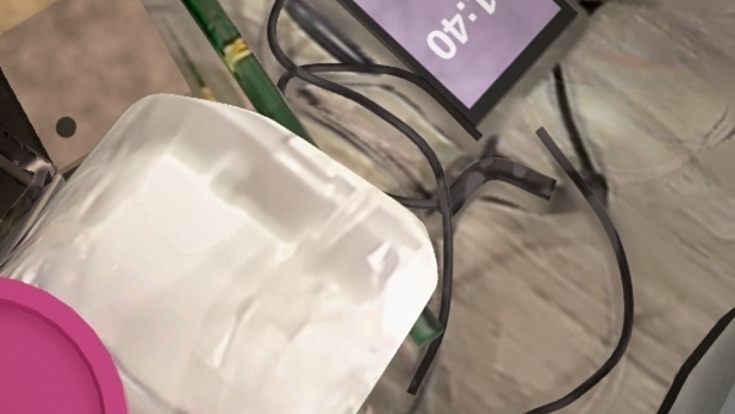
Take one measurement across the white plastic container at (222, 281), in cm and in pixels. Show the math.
Physical span: about 17.7 cm
Endpoints: (69, 179), (375, 383)
Span in pixels = sqrt((375 - 69)^2 + (383 - 179)^2) = 368 px
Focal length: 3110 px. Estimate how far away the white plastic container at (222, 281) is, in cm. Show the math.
Depth = focal length * physical span / span in pixels = 3110 * 17.7 / 368 = 149.6 cm
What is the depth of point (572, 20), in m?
1.625
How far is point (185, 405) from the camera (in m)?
1.466
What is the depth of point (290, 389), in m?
1.469
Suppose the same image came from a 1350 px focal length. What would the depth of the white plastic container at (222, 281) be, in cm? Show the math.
Depth = focal length * physical span / span in pixels = 1350 * 17.7 / 368 = 64.9 cm
